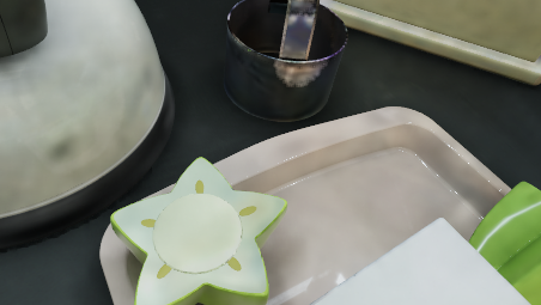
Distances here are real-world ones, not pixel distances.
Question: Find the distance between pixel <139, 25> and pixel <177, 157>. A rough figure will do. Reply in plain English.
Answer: The 3D distance between pixel <139, 25> and pixel <177, 157> comes to 5 cm.

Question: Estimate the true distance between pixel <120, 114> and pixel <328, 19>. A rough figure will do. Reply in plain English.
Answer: The Euclidean distance from pixel <120, 114> to pixel <328, 19> measures 11 cm.

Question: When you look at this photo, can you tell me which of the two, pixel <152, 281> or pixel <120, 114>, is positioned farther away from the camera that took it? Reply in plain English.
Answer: Comparing pixel <152, 281> with pixel <120, 114>, the object at greater depth is pixel <120, 114>.

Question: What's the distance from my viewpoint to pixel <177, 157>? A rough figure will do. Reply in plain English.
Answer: Along the camera's viewing axis, pixel <177, 157> is 17 cm out.

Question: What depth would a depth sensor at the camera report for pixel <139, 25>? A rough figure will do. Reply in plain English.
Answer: The camera depth at pixel <139, 25> is 15 cm.

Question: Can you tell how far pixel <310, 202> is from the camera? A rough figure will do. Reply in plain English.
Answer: Looking through the camera, pixel <310, 202> is about 16 cm away.

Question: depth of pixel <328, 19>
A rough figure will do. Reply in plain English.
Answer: Pixel <328, 19> appears at a camera distance of 20 cm.

